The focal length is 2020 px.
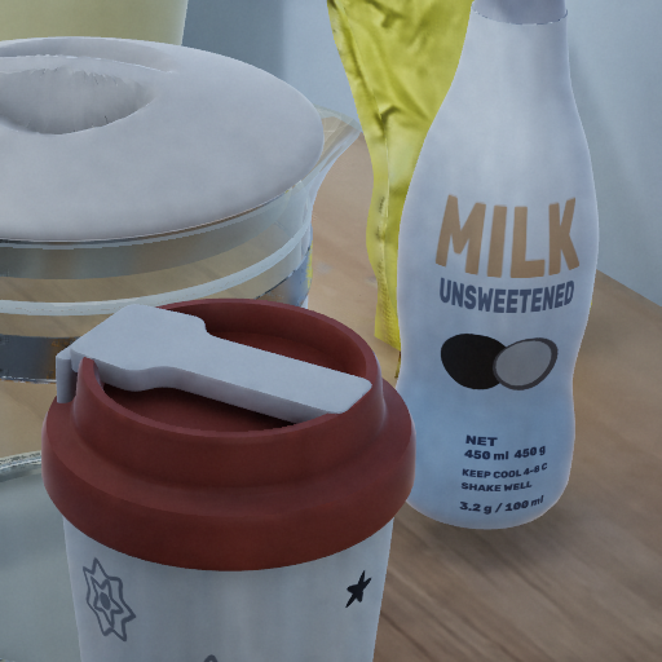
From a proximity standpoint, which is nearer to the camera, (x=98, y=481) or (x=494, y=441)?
(x=98, y=481)

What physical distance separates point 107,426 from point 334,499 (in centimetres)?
5.2

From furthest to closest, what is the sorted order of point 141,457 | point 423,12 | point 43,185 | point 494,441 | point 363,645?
1. point 423,12
2. point 494,441
3. point 43,185
4. point 363,645
5. point 141,457

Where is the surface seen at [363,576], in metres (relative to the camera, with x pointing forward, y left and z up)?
(0.461, -0.007, -0.056)

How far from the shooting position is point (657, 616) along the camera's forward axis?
2.290 feet

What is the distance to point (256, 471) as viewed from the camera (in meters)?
0.43

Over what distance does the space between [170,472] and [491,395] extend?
0.26 meters

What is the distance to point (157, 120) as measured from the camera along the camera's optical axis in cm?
57.0

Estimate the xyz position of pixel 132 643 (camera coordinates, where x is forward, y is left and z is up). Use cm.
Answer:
(45.7, 4.5, -7.1)

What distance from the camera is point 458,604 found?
27.58 inches

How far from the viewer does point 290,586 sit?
1.460 feet

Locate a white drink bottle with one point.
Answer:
[471,341]

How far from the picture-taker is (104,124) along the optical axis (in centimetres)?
58.9

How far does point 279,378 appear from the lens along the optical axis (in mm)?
454

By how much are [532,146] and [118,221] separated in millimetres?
167

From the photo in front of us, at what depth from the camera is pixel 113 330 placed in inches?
18.58

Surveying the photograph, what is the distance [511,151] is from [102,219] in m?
0.17

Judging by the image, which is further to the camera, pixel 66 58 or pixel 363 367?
pixel 66 58
